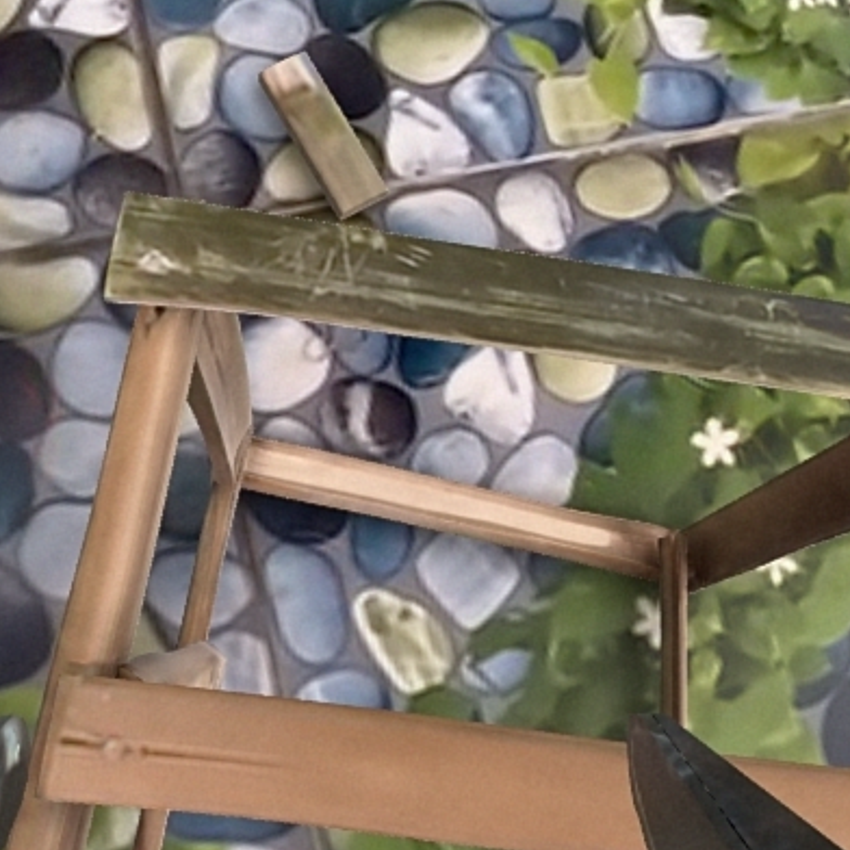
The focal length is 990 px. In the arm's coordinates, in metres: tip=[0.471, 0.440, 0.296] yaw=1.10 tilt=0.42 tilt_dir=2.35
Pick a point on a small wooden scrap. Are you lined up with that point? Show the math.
Small wooden scrap: at (311, 124)
Where the gripper would land: (261, 592)
Error right in the picture ~ 0.017 m
Error up in the picture ~ 0.209 m
Picture right, in the arm's axes = (cos(yaw), sin(yaw)) = (cos(1.10), sin(1.10)) = (0.454, 0.891)
Picture up, in the arm's axes = (-sin(yaw), cos(yaw)) = (-0.891, 0.454)
Move = error right * picture right + error up * picture up = 0.017 * (0.454, 0.891) + 0.209 * (-0.891, 0.454) = (-0.179, 0.110) m
New position = tip + move = (0.471, 0.440) + (-0.179, 0.110) = (0.292, 0.550) m
Distance to move = sqrt((-0.179)**2 + 0.110**2) = 0.210 m
Lined up (within 0.02 m)? 0.210 >= 0.02, so no
